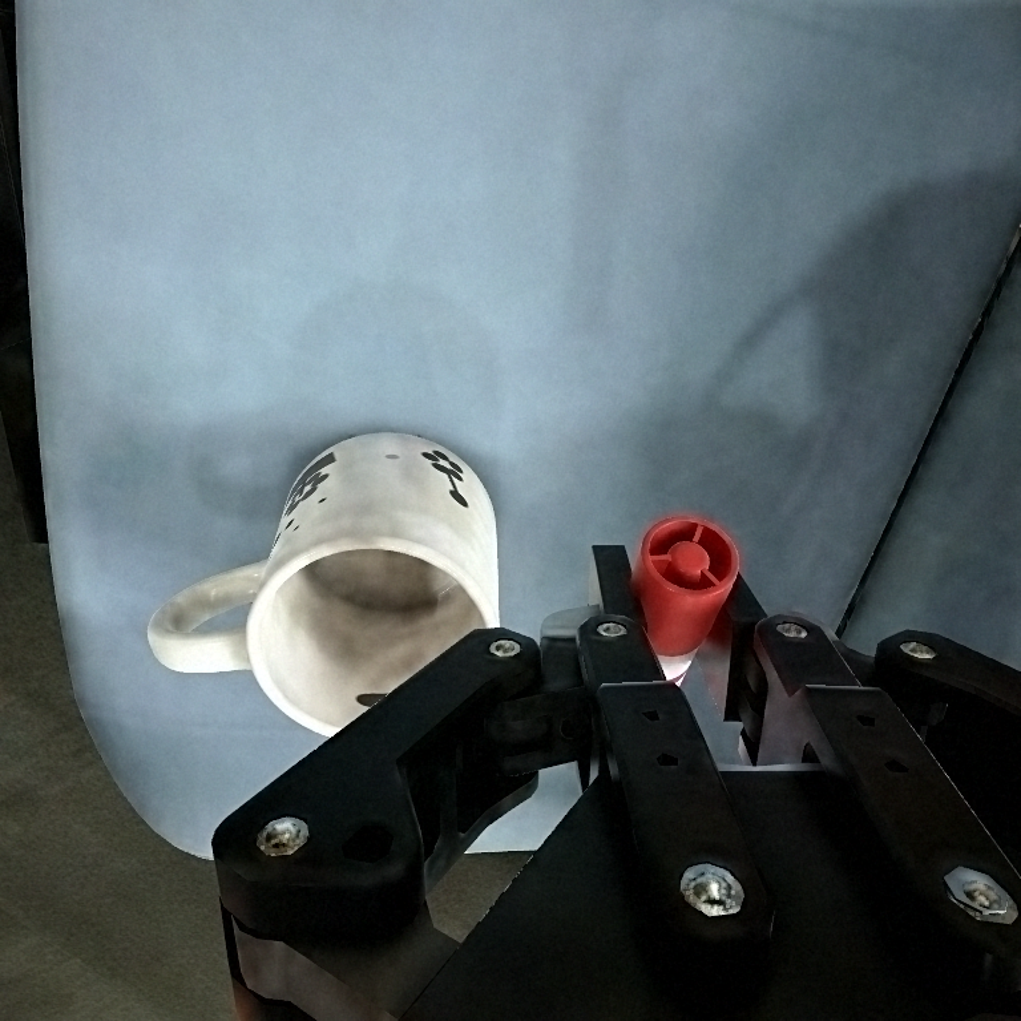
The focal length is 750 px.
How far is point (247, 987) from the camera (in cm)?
8.5
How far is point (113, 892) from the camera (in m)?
1.302
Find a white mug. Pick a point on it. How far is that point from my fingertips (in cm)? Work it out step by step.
Where the fingertips would meet: at (653, 586), depth: about 17.2 cm
White mug: at (378, 512), depth: about 26.1 cm
Ahead = object depth - fingertip depth = 26.1 - 17.2 = 8.9 cm
Right of the fingertips: about -7.9 cm
Down from the fingertips: about -1.7 cm
Total distance = sqrt(ahead^2 + right^2 + down^2) = sqrt(8.9^2 + (-7.9)^2 + (-1.7)^2) = 12.0 cm
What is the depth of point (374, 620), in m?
0.358
